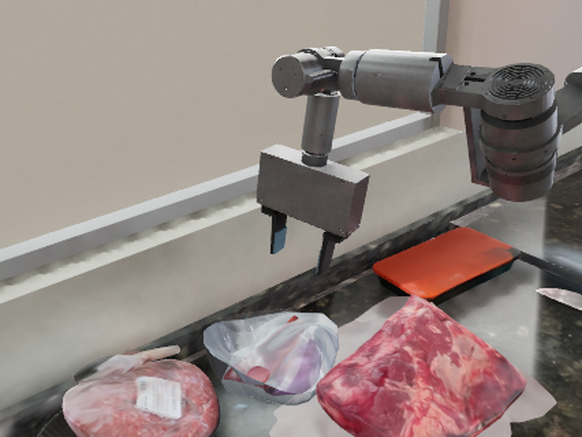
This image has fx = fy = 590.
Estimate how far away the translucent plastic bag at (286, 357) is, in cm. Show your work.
Real span ≈ 20.5 cm
Opposite edges: (207, 357), (335, 357)
Apparent span = 335 − 207 = 128 px
Depth = focal length × real span ÷ apparent span = 590 × 20.5 ÷ 128 = 94.5 cm
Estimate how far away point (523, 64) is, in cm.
58.5
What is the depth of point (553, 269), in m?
1.136
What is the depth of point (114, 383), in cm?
81.1
